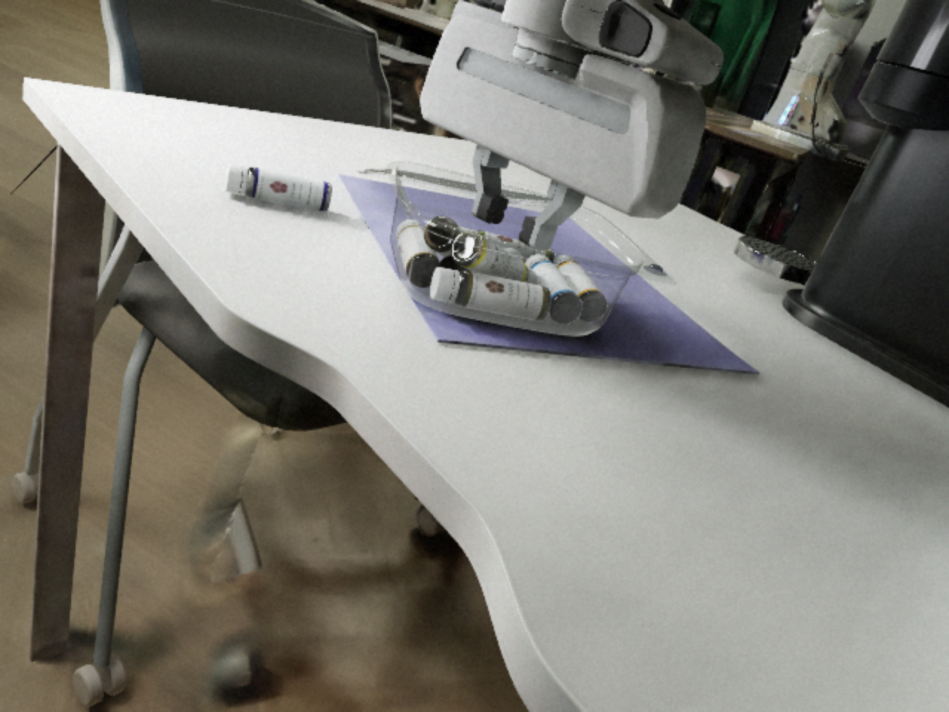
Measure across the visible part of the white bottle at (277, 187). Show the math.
Physical size: about 6.3 cm
Opposite edges: (246, 181), (330, 198)
Apparent size = sqrt((330 - 246)^2 + (198 - 181)^2) = 86 px
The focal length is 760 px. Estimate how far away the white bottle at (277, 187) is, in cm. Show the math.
Depth = focal length * physical size / apparent size = 760 * 6.3 / 86 = 55.7 cm
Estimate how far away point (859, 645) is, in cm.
31.4
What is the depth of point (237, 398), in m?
0.838
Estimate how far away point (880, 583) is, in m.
0.361
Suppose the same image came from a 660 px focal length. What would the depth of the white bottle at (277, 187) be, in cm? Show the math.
Depth = focal length * physical size / apparent size = 660 * 6.3 / 86 = 48.3 cm
